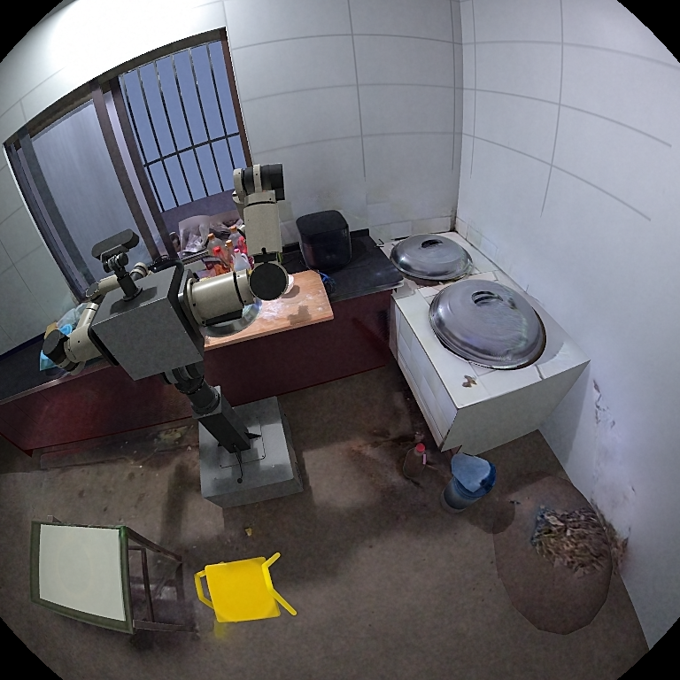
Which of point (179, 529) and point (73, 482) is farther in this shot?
point (73, 482)

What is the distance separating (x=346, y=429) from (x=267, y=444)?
0.529 meters

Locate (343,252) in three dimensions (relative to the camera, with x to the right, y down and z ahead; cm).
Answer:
(1.6, -45.1, 151.9)

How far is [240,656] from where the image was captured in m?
0.862

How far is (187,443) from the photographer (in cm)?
179.1

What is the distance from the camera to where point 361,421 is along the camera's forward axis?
1.819 metres

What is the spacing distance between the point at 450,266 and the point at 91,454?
2.907 meters

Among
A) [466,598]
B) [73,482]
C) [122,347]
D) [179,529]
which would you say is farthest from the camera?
[73,482]

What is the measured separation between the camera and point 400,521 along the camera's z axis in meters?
1.368

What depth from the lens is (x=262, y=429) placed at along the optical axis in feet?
4.990

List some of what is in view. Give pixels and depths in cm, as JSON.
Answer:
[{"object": "steel pot lid", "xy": [430, 258], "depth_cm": 158.7}, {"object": "domed metal cookware", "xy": [489, 315], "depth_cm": 118.4}, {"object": "big bottle", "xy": [421, 456], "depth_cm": 136.6}, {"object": "bag", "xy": [189, 231], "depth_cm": 165.1}, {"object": "black rice cooker", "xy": [315, 230], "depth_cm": 144.1}, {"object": "blue drum", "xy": [468, 484], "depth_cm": 110.7}]

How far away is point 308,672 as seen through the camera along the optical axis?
31.99 inches

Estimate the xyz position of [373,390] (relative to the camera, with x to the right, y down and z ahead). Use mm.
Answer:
(220, 331, 1974)

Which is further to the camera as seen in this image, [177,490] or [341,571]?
[177,490]

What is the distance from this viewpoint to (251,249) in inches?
29.86

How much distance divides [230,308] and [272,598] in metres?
1.207

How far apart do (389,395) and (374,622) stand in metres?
1.380

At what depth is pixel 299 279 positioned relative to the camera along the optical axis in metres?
1.514
